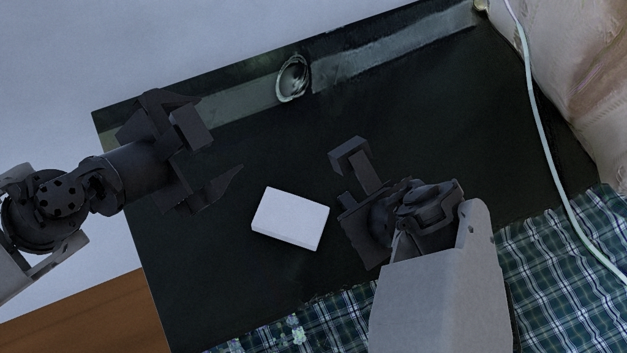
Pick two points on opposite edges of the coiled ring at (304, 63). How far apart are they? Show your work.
True size ≈ 4.2 cm
Opposite edges: (279, 72), (303, 84)
Size in the image = √((303 − 279)² + (84 − 72)²) = 27 px
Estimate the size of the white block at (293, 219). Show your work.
True size ≈ 9.1 cm
Opposite edges: (258, 207), (323, 229)
Size in the image = √((323 − 258)² + (229 − 207)²) = 69 px
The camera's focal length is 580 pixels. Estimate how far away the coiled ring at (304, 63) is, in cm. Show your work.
Distance = focal length × true size ÷ size in the image = 580 × 4.2 ÷ 27 = 90.2 cm
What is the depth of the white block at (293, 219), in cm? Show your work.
Distance = focal length × true size ÷ size in the image = 580 × 9.1 ÷ 69 = 76.5 cm
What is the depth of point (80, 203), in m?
0.512
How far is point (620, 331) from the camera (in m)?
0.736
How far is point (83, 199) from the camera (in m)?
0.515
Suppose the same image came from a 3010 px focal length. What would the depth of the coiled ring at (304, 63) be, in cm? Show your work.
Distance = focal length × true size ÷ size in the image = 3010 × 4.2 ÷ 27 = 468.2 cm
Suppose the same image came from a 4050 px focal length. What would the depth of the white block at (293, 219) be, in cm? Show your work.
Distance = focal length × true size ÷ size in the image = 4050 × 9.1 ÷ 69 = 534.1 cm
